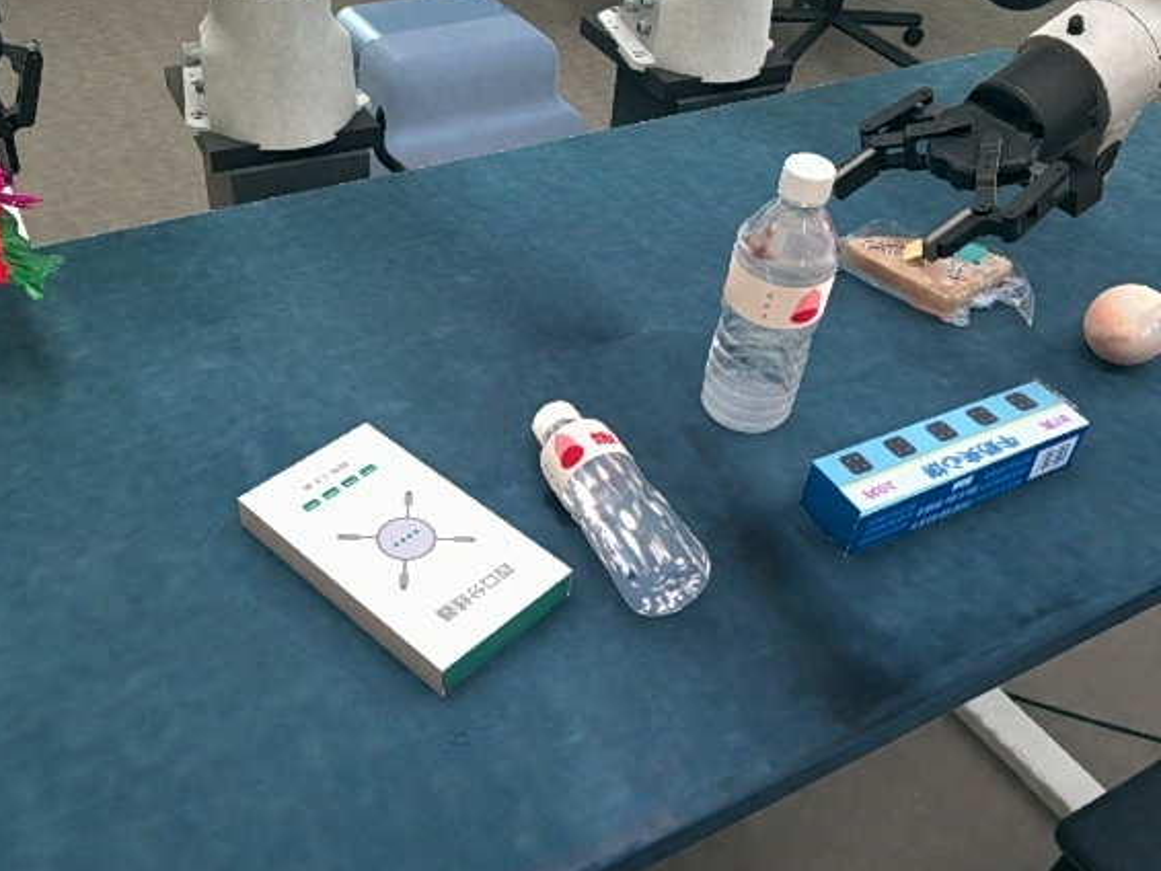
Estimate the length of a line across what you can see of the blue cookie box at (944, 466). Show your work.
True span ~ 6.5 cm
Opposite edges: (926, 421), (962, 509)
Apparent span = sqrt((962 - 926)**2 + (509 - 421)**2) = 95 px
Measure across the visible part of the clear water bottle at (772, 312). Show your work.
True span ~ 6.7 cm
Opposite edges: (721, 298), (817, 325)
Apparent span = sqrt((817 - 721)**2 + (325 - 298)**2) = 100 px
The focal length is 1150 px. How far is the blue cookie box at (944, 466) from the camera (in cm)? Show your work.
Depth = focal length * true span / apparent span = 1150 * 6.5 / 95 = 78.7 cm
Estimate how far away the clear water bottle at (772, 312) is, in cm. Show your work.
Depth = focal length * true span / apparent span = 1150 * 6.7 / 100 = 77.0 cm
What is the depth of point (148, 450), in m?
0.800
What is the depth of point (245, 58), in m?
1.063
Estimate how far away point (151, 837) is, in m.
0.582
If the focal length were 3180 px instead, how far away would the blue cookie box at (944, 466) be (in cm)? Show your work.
Depth = focal length * true span / apparent span = 3180 * 6.5 / 95 = 217.6 cm
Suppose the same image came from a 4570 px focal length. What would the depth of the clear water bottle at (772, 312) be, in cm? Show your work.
Depth = focal length * true span / apparent span = 4570 * 6.7 / 100 = 306.2 cm
